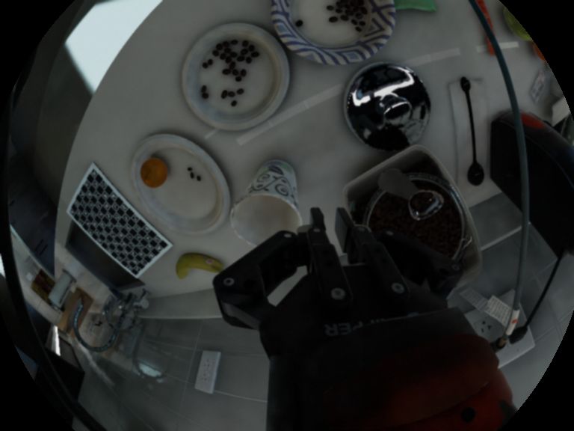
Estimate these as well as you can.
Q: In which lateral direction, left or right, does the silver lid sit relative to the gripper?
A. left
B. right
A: B
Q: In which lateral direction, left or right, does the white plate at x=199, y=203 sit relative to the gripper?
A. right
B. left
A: B
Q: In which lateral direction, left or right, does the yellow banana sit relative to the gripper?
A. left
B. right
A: A
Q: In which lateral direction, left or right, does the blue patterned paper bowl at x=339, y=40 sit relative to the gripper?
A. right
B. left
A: A
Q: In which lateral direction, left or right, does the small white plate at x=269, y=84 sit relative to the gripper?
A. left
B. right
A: A
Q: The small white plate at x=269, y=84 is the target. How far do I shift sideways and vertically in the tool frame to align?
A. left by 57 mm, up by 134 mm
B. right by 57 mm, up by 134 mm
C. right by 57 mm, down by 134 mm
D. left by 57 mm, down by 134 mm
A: A
